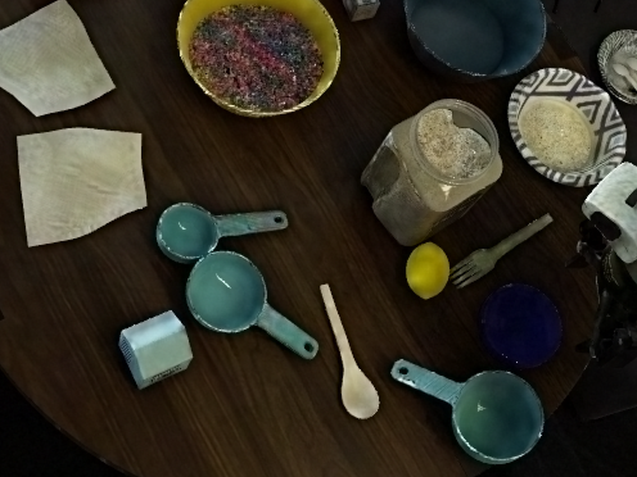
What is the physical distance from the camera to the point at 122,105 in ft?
3.708

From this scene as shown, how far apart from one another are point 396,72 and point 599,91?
244 mm

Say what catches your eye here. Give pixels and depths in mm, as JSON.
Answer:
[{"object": "blue lid", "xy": [509, 327], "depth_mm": 1121}, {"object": "small teal measuring cup", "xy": [175, 237], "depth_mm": 1085}, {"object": "patterned bowl", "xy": [572, 122], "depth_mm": 1251}, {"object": "dark blue bowl", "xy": [493, 3], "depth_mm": 1271}, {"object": "napkin", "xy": [21, 55], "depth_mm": 1122}]

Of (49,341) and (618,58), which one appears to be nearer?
(49,341)

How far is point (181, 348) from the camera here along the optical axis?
98.6cm

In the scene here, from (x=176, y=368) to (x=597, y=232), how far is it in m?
0.441

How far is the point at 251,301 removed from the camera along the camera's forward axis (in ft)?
3.519

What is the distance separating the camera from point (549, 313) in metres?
1.138

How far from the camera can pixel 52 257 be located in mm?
1056

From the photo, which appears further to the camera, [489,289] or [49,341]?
[489,289]

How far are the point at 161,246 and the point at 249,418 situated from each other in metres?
0.191

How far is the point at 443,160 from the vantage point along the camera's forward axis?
106.9cm

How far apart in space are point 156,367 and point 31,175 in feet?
0.825

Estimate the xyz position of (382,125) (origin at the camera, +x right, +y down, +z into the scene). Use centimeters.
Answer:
(7.3, -13.0, 119.3)

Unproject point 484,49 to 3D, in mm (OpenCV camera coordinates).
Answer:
(201, -229, 1260)

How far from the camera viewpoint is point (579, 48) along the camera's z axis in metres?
2.115

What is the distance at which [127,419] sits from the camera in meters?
1.017
